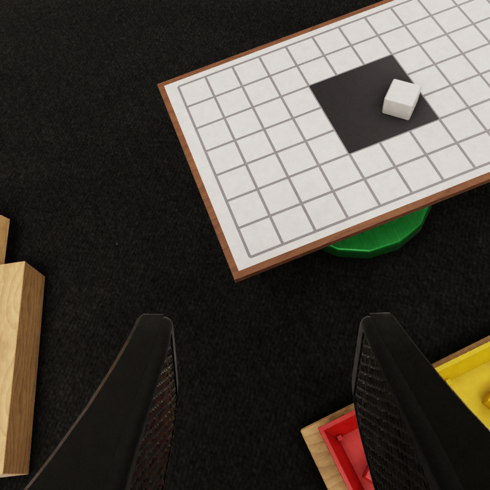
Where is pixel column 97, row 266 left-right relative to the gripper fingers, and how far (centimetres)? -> 11.1 cm to the left, roughly.
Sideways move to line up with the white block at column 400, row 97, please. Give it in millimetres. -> That's 75 mm to the right.
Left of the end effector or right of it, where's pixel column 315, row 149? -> That's right.
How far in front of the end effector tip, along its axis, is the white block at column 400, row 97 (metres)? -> Roughly 0.178 m.
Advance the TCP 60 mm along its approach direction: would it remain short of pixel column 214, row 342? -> Yes.
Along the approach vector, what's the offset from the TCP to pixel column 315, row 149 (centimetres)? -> 16.9 cm or so.
